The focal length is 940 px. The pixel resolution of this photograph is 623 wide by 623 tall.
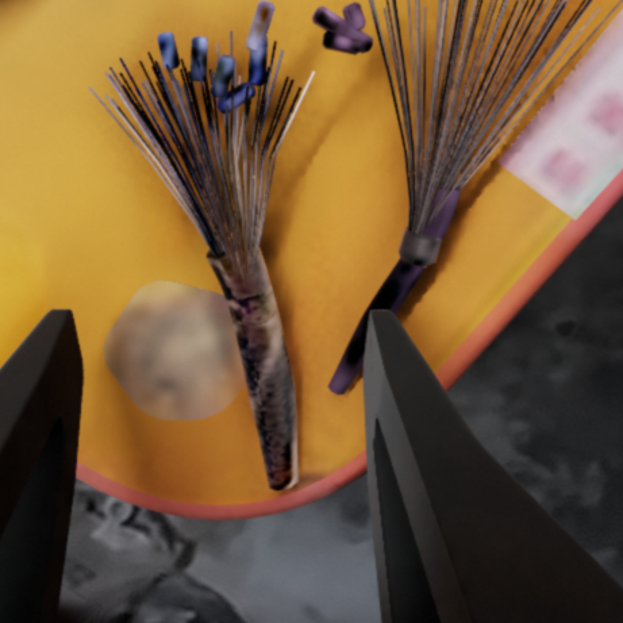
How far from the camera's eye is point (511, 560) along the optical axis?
86mm

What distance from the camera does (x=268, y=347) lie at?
0.14 m

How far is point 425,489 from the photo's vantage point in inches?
3.78

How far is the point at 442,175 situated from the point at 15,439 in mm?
65

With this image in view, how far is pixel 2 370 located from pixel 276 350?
0.145 ft

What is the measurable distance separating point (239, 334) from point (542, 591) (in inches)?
2.74

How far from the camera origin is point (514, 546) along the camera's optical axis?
88mm

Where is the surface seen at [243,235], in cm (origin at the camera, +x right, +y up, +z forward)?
(-1.0, 1.1, 13.3)

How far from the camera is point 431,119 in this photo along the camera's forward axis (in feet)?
0.40

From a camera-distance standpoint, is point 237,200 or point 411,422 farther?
point 237,200

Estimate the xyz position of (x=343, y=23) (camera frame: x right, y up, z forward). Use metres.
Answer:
(0.004, 0.035, 0.115)

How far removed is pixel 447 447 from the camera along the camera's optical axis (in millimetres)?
102

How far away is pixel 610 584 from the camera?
0.08 meters

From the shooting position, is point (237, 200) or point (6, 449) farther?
point (237, 200)

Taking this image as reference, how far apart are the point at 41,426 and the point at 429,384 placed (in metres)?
0.05

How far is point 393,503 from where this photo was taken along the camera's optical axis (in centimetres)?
12.6

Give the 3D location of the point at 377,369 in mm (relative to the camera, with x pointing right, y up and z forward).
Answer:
(9, -7, 123)

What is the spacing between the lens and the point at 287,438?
152 millimetres
